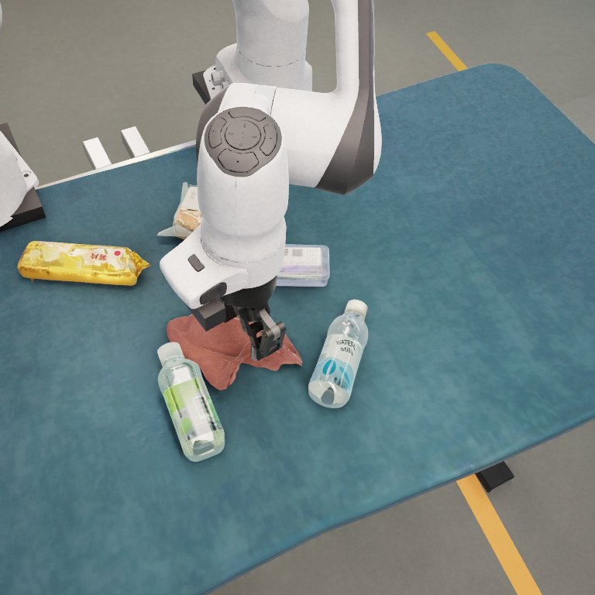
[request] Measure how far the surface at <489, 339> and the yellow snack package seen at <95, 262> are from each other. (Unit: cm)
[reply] 57.9 cm
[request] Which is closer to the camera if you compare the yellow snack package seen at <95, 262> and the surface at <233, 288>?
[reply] the surface at <233, 288>
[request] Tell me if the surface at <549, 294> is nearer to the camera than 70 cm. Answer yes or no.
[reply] no
